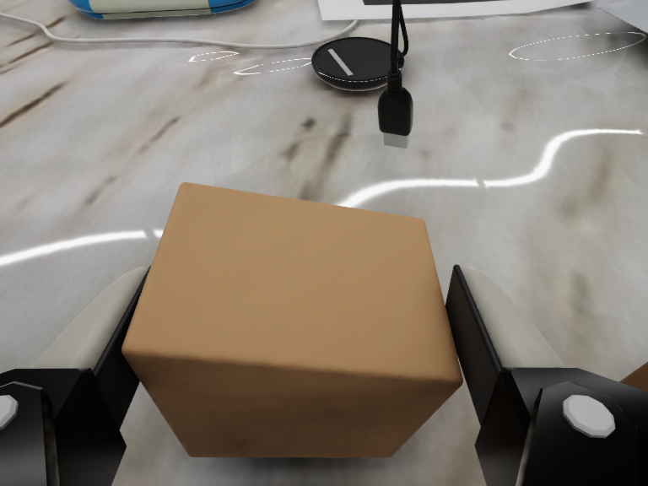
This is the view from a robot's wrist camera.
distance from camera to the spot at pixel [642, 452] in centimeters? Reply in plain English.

The camera's distance to the spot at pixel [642, 452] comes out to 6.1 centimetres.

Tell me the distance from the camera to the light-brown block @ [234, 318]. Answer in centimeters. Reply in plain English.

In camera coordinates, the light-brown block @ [234, 318] has a depth of 9.2 centimetres.

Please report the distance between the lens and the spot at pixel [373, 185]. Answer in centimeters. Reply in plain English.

The z-distance from the camera to the spot at pixel [373, 185] is 22.3 centimetres.

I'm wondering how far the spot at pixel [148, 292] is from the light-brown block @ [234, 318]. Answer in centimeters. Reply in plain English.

A string stretched from the light-brown block @ [234, 318] to the spot at pixel [148, 292] would measure 1.9 centimetres.

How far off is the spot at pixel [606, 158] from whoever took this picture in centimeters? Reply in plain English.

The spot at pixel [606, 158] has a depth from the camera of 23.4 centimetres.

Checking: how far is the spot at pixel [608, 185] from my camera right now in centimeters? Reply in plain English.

The spot at pixel [608, 185] lies at roughly 22.1 centimetres from the camera.

